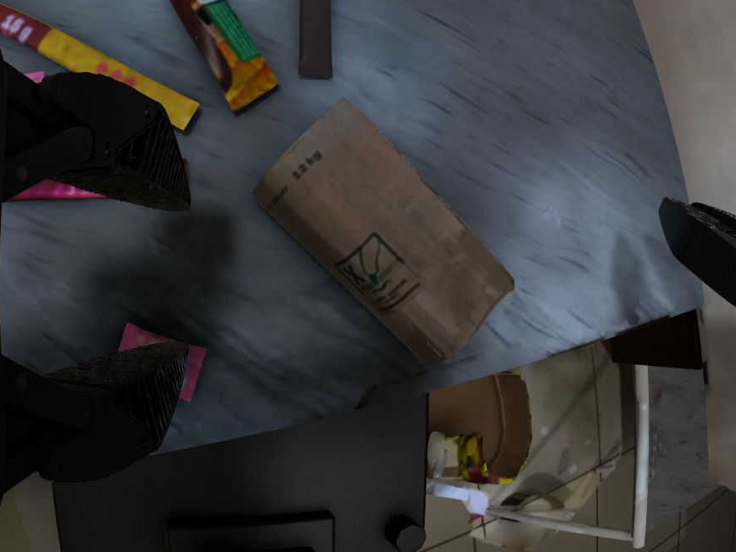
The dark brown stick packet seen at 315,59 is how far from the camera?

Approx. 0.307 meters

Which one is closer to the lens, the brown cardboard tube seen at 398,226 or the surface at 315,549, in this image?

The brown cardboard tube seen at 398,226

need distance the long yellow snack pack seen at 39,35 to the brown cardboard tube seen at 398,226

Approx. 0.239 meters

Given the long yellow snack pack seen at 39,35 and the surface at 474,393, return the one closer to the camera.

The long yellow snack pack seen at 39,35

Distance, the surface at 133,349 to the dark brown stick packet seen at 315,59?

Approx. 0.214 meters

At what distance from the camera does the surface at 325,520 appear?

Approx. 0.711 meters

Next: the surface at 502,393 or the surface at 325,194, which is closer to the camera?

The surface at 325,194

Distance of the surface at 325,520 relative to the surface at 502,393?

Approx. 0.598 meters

